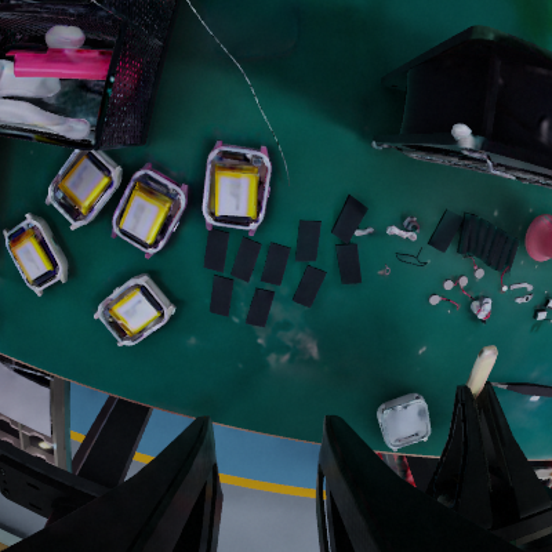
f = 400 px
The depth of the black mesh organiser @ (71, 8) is 12 centimeters.
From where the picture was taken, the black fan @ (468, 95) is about 12 centimeters away.
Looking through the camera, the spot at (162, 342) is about 26 centimeters away.
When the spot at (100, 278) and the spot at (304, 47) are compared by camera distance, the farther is the spot at (100, 278).
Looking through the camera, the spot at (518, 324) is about 26 centimeters away.
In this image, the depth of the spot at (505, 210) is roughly 23 centimeters.
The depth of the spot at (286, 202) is 23 centimeters.
